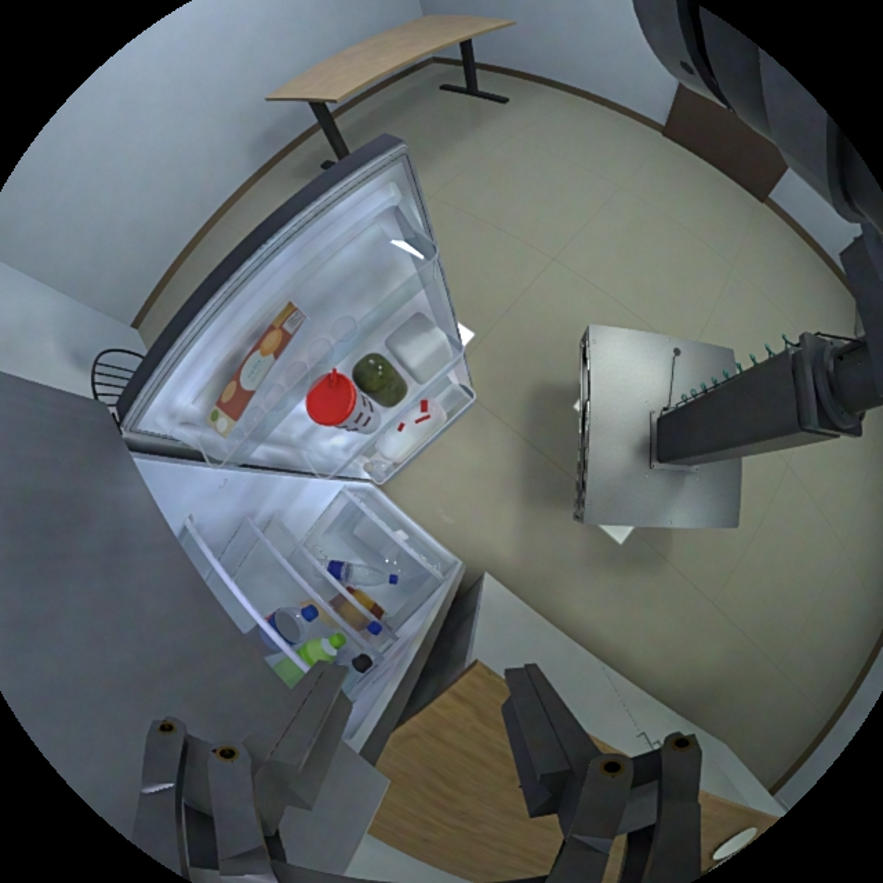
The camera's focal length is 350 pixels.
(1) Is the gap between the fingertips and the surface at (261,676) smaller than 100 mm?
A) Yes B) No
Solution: B
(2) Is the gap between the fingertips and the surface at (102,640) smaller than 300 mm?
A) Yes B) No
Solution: A
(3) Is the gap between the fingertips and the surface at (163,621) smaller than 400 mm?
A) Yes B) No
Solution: A
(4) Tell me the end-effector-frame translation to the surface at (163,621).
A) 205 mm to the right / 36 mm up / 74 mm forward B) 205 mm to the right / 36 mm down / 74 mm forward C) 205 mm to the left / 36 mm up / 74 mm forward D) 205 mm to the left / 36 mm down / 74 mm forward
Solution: D
